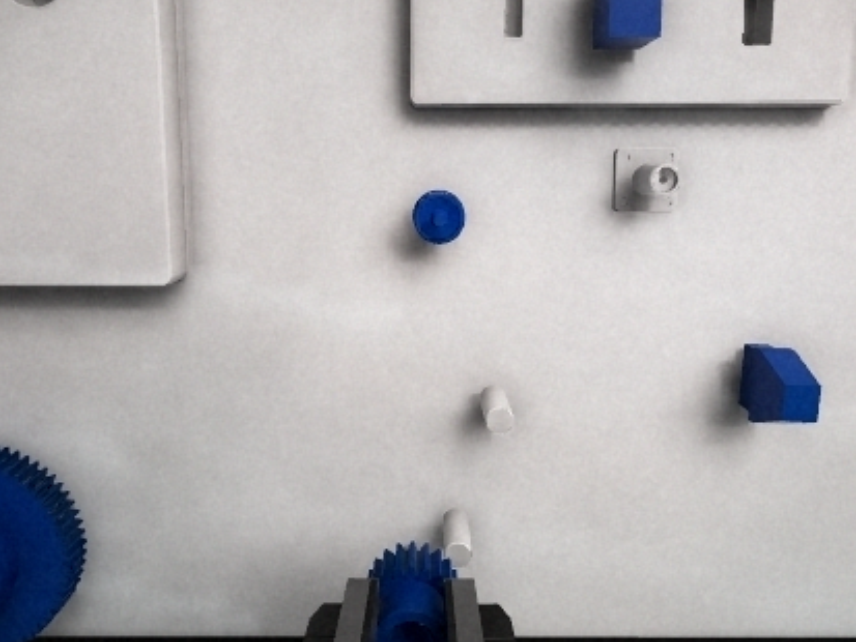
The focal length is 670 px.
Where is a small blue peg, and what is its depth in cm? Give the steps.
Pixel: (438, 210)
Endpoints: (438, 190), (438, 243)
Apparent size = 243 - 190 = 53 px
True size ≈ 1.4 cm
Distance = focal length * true size / apparent size = 670 * 1.4 / 53 = 17.7 cm
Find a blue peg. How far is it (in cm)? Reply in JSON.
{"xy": [786, 380], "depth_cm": 17.2}
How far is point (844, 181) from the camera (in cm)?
18.9
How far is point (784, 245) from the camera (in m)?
0.192
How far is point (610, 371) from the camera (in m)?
0.196
